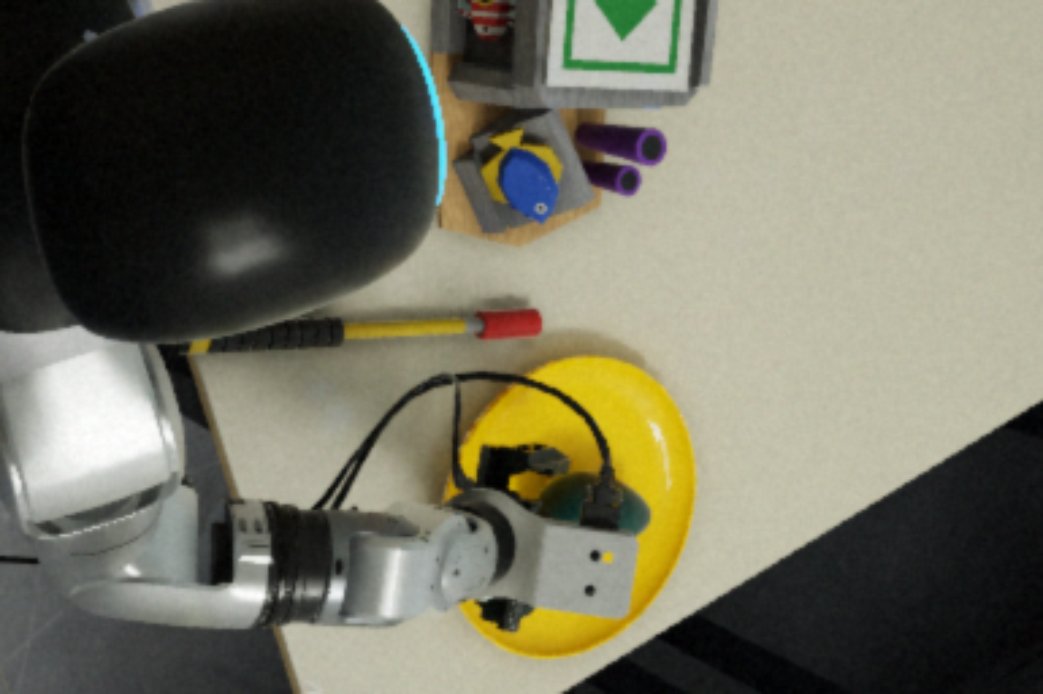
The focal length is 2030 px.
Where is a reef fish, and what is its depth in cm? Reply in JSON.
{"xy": [535, 172], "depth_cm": 126.0}
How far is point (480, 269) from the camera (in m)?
1.301
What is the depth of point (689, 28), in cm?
123.4
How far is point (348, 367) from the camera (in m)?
1.256
